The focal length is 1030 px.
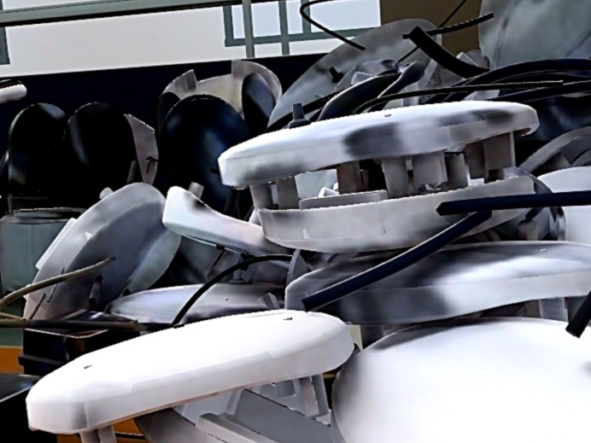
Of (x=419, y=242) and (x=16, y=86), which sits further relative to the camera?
(x=16, y=86)

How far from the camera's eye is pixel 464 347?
31.9cm

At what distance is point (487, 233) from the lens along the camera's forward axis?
1.499 feet

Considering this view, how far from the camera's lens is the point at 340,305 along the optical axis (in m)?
0.354

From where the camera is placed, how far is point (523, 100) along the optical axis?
0.477 m

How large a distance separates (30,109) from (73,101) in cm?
157.9

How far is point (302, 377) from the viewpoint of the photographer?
11.56 inches

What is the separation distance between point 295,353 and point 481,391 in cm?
5.5

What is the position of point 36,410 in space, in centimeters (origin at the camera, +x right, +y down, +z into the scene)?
(-7.6, 5.6, 30.0)

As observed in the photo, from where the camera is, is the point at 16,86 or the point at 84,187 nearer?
the point at 84,187

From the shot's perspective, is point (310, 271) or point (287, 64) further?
point (287, 64)

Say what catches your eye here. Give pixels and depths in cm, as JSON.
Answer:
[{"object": "flat white cover", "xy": [90, 411], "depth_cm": 27.6}, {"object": "white oval cover", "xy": [398, 140], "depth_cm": 35.9}]

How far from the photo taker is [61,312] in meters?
0.542

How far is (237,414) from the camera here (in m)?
0.376

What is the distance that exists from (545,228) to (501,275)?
118 mm

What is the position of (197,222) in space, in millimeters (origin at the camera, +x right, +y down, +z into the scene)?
(-49, 0, 517)

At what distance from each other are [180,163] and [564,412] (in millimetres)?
396

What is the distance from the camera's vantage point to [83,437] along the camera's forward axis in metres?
0.297
